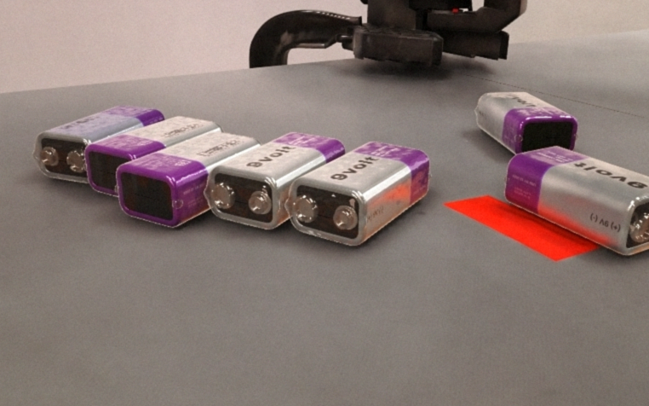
Question: Which would the camera see as farther away: the point at [501, 48] or the point at [237, 393]?
Answer: The point at [501, 48] sits farther back.

Question: Which of these is closer to the viewer: the point at [519, 401] or the point at [566, 45]?
Answer: That would be the point at [519, 401].

Question: In terms of distance to the camera, which is greater: the point at [548, 312] or the point at [492, 403]?
Answer: The point at [548, 312] is the farther one.

Question: I'm checking: the point at [460, 337] further than 11 cm from the camera?
Answer: yes

Question: Estimate, in the real 3D scene, the distance from the point at [501, 48] to the point at [460, 337]. Give it in cm. No need to be exact.
Answer: It comes to 31 cm.

